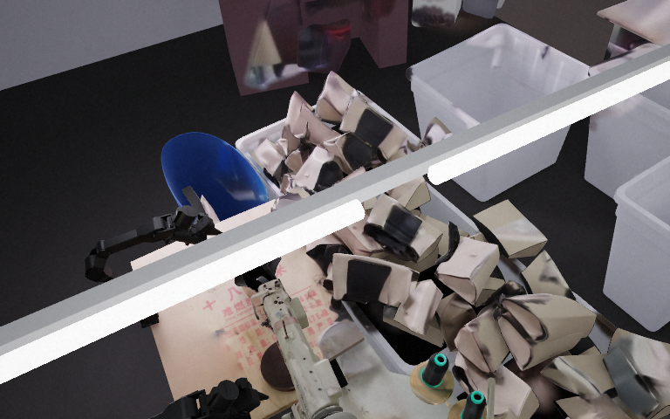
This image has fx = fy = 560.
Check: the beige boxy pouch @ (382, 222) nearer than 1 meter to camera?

No

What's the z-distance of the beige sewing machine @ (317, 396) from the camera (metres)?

1.48

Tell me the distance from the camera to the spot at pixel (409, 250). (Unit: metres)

2.10

